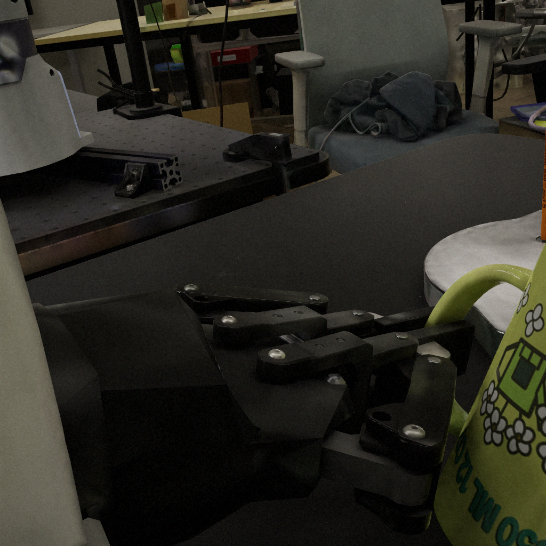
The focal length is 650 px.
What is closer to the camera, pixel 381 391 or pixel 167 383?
pixel 167 383

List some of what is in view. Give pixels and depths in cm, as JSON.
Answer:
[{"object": "crumpled dark cloth", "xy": [415, 114], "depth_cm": 176.5}]

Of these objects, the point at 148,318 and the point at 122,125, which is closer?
the point at 148,318

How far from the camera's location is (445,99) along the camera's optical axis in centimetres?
181.9

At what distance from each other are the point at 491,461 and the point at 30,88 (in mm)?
611

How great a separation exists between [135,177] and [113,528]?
1.836ft

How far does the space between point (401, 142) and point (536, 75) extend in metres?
0.393

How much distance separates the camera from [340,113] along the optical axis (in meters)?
1.894

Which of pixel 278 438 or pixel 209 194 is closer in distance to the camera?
pixel 278 438

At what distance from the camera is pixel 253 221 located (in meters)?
0.607

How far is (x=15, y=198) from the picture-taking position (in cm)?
71.7

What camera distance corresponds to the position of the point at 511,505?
18.4 centimetres

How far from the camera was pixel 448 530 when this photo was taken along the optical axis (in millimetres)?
203

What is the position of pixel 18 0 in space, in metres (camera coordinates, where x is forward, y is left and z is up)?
(0.644, 0.251, 0.269)

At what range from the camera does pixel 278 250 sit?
537 mm

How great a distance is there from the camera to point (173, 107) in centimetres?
106.8

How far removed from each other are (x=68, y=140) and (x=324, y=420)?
0.606 meters

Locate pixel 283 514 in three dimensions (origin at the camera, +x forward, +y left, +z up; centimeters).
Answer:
(27.9, -0.4, -10.3)
